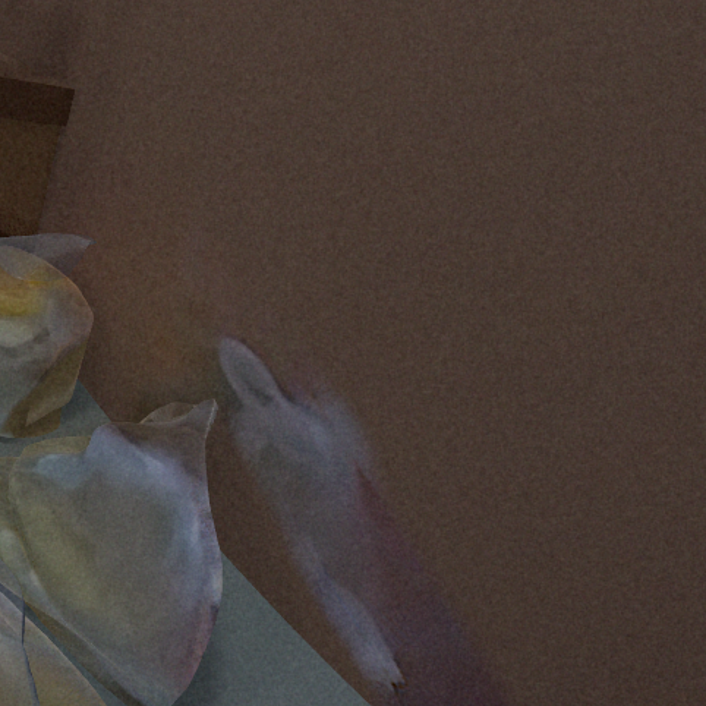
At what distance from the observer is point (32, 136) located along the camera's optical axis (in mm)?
693

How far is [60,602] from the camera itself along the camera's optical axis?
393 mm

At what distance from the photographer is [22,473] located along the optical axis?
1.498 ft

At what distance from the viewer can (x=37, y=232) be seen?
78.6 cm

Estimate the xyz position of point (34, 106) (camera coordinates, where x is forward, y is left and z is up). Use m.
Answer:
(0.654, 0.414, 0.323)

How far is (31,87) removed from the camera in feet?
2.084

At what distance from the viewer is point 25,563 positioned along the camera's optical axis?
420 mm

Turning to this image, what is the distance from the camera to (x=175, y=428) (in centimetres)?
51.4

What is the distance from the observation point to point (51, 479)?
459 mm

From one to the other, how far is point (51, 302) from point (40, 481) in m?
0.282

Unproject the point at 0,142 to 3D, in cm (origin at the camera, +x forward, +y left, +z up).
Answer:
(65.9, 46.7, 27.7)

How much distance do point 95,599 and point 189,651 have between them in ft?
0.292

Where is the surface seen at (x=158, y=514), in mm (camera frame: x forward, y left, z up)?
(447, 148, -133)

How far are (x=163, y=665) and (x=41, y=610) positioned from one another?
0.477ft

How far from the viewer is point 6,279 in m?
0.660
